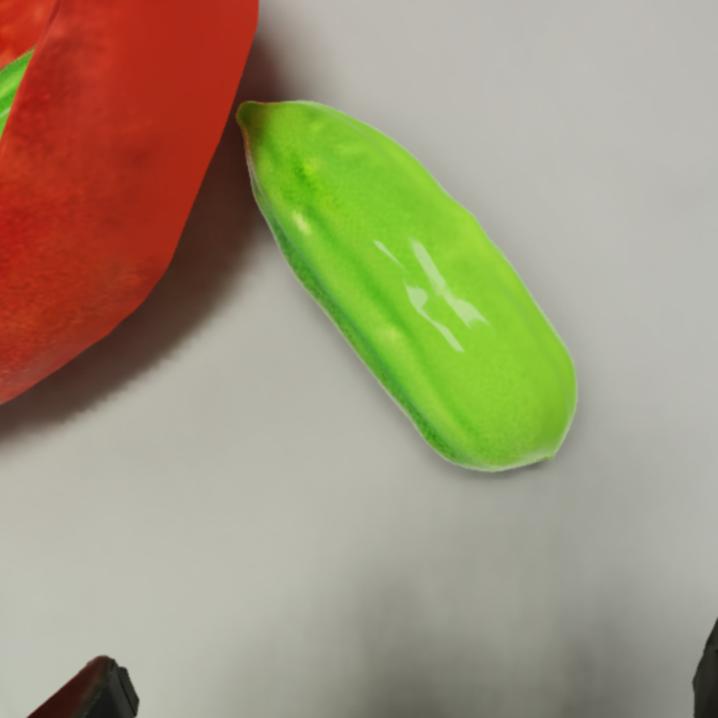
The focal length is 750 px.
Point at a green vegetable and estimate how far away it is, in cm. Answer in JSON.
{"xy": [433, 326], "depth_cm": 17.3}
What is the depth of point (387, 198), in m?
0.18
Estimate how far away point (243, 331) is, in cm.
22.3
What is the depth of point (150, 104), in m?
0.14
